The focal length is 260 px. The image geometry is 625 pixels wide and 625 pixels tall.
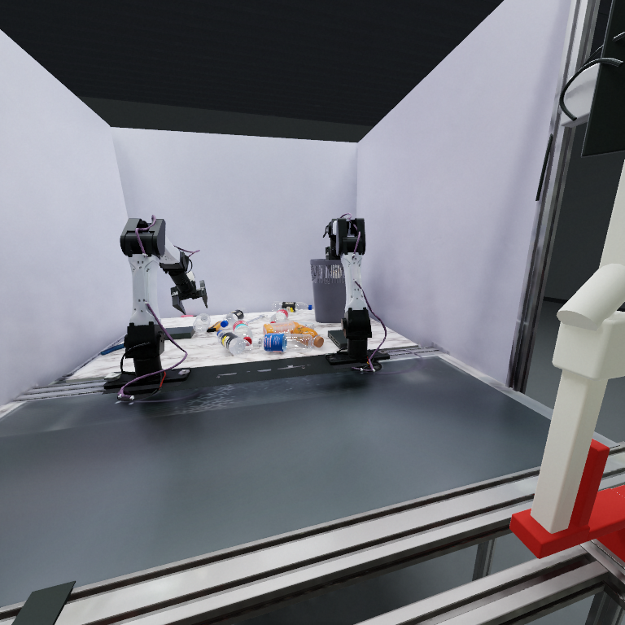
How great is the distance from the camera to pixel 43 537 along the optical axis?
32.1 cm

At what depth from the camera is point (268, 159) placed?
1.376 meters

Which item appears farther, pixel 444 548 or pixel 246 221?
pixel 246 221

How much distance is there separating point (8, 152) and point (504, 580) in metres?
1.288

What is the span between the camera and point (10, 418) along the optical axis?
55.6cm

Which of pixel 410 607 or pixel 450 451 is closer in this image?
pixel 410 607

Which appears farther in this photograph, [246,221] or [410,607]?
[246,221]

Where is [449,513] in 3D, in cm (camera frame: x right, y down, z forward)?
(18.2, 26.7, 34.4)

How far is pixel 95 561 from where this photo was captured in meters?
0.296

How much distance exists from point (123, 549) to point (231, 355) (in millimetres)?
598

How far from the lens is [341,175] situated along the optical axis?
1.465 meters

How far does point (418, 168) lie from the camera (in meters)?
0.964

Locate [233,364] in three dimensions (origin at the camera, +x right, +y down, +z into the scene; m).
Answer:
(-0.244, 0.163, 0.805)

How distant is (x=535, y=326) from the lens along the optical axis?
599 millimetres

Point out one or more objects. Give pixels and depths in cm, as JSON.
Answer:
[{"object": "plastic soda bottle", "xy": [231, 344], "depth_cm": 85.3}, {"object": "grey bin", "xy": [332, 311], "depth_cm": 123.8}]

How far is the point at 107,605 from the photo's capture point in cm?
26.0

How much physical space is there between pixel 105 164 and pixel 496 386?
5.518 feet

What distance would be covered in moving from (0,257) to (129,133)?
948 mm
